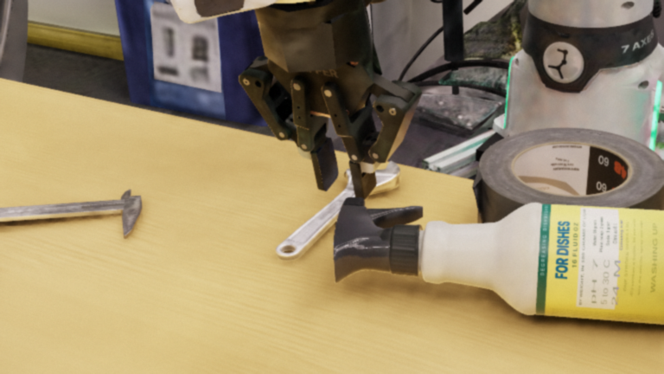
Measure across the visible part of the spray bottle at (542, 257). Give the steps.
Actual size ~ 6.7 cm
Edges: (539, 314), (545, 204)
Size in pixels = sqrt((545 - 539)**2 + (314 - 204)**2) = 110 px
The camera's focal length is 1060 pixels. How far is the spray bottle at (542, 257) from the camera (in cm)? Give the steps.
Depth = focal length * actual size / size in pixels = 1060 * 6.7 / 110 = 64.6 cm
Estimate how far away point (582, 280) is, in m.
0.616
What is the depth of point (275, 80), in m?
0.759
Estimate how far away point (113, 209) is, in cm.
80.2
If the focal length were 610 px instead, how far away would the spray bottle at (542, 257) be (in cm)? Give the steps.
Depth = focal length * actual size / size in pixels = 610 * 6.7 / 110 = 37.2 cm
